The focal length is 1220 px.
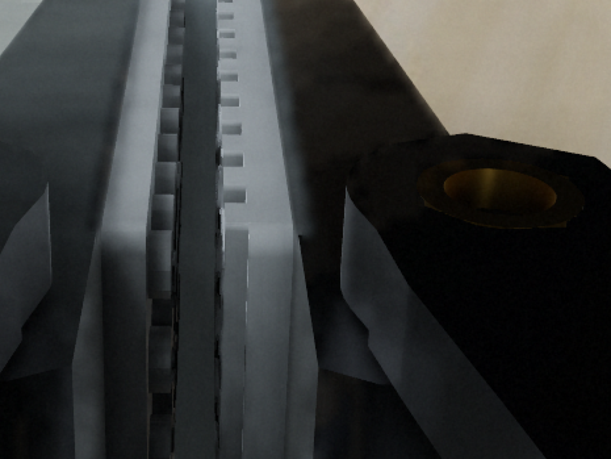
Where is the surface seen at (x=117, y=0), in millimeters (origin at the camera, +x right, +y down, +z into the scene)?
(-13, -15, 81)

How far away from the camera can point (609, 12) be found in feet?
0.838

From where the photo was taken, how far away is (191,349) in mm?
84

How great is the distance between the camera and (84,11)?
0.078 metres

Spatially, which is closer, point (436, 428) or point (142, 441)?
point (436, 428)

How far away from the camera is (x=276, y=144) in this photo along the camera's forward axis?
0.204 ft

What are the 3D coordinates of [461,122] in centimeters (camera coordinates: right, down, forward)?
(3.1, -2.1, 24.4)

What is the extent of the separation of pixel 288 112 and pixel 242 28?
0.058 feet

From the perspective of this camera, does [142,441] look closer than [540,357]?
No

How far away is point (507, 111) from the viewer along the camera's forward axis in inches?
9.68

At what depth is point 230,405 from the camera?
0.190 ft

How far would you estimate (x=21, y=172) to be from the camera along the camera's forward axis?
44 mm

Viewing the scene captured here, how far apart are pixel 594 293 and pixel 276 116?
0.100 feet

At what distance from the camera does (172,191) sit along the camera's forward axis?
6.2 cm

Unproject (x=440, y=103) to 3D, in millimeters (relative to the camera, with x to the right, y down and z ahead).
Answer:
(27, -25, 246)

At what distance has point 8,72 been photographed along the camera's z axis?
0.067 m

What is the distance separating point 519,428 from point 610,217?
1.4 cm

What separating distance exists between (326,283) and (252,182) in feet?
0.039
